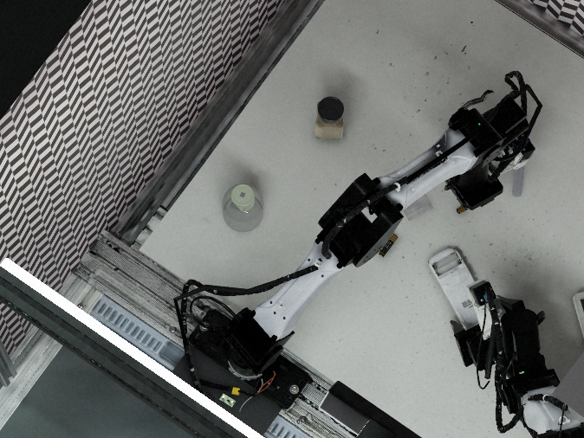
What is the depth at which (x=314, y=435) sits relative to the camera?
12.648 ft

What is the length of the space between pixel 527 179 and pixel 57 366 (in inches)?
32.71

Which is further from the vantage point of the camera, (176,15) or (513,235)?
(513,235)

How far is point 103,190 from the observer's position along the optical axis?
377.6cm

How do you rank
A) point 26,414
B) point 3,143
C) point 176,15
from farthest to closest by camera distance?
1. point 26,414
2. point 176,15
3. point 3,143

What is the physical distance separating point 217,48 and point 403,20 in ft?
1.148

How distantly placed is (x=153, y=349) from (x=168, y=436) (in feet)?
0.477

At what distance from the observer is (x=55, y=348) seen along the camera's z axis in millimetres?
3889

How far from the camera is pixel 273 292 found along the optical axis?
12.849 feet

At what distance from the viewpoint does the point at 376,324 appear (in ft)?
12.811

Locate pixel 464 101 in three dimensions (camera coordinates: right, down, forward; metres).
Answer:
(0.288, -0.196, 4.005)

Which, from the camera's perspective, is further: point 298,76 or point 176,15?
point 298,76

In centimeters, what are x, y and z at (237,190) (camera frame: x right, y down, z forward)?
(-8.7, -4.5, 384.4)

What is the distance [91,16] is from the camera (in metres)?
3.113

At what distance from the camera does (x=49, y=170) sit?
3.398 m

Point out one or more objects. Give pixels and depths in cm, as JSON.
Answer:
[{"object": "black lidded jar", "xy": [334, 133], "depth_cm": 394.5}]

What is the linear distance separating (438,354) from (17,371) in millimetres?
682

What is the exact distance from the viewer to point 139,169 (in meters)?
3.908
